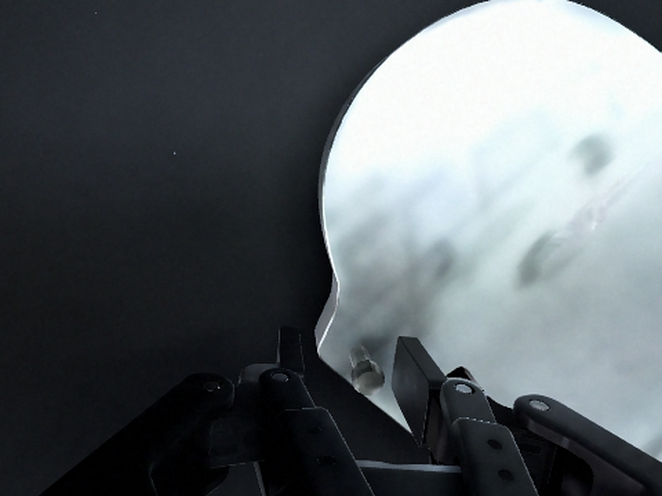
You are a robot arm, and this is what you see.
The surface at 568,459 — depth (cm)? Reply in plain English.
I'd say 12.1 cm.

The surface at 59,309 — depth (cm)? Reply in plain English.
I'd say 18.5 cm.

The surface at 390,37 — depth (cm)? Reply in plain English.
I'd say 17.7 cm.

